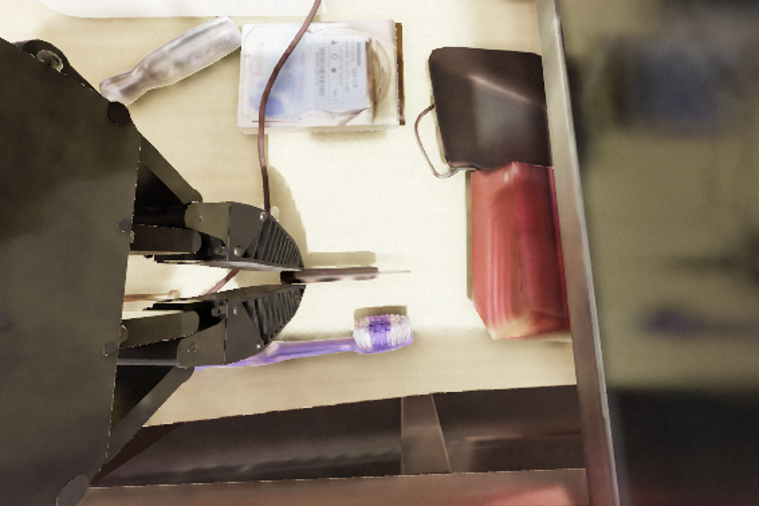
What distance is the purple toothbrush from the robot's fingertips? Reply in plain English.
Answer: Straight-line range from the fingertips to the purple toothbrush: 6.9cm.
